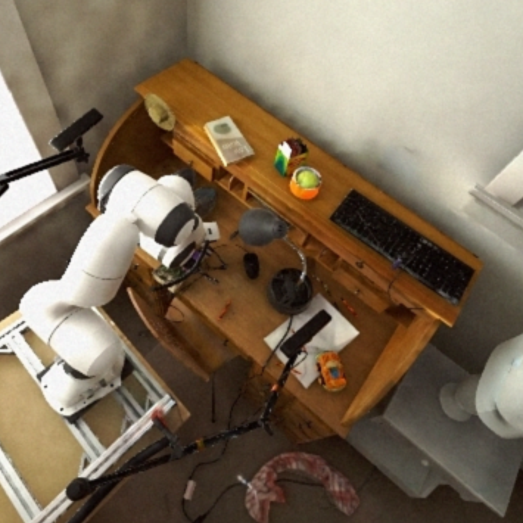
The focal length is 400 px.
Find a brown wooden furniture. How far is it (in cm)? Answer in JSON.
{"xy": [342, 270], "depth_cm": 132.9}
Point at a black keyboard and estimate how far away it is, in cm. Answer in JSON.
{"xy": [438, 279], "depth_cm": 113.3}
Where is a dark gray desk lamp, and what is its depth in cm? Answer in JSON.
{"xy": [262, 229], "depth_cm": 118.9}
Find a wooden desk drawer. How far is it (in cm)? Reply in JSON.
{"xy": [192, 156], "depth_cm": 149.9}
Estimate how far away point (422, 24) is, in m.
1.002
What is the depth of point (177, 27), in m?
1.513
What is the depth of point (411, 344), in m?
1.158
